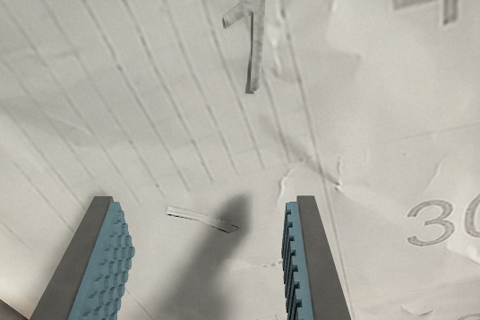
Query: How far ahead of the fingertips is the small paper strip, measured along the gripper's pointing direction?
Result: 0.030 m.
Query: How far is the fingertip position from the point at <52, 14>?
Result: 0.071 m.
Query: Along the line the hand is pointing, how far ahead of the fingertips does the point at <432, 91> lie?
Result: 0.034 m.
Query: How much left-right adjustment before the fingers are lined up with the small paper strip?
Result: Left by 0.006 m.
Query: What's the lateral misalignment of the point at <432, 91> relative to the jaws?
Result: Right by 0.069 m.
